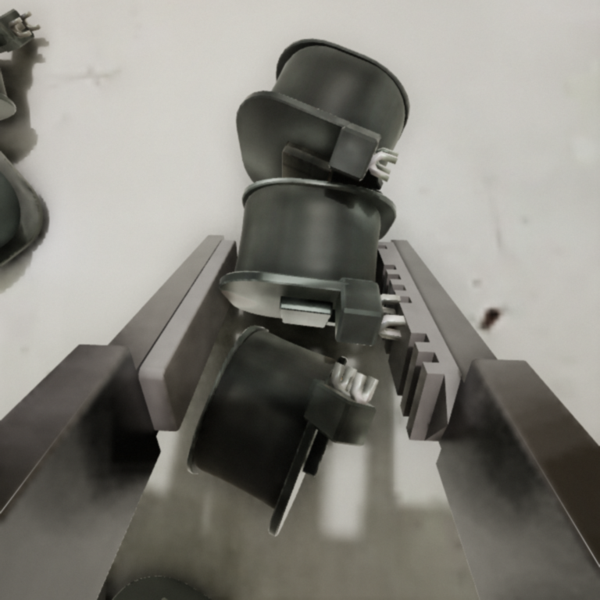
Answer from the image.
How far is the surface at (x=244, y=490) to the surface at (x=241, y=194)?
roughly 0.069 m

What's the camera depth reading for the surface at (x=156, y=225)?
roughly 0.091 m

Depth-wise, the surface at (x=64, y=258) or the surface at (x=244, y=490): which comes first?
the surface at (x=244, y=490)

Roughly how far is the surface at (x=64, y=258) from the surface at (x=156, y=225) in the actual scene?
roughly 0.026 m

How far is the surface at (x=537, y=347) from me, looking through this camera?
roughly 0.086 m

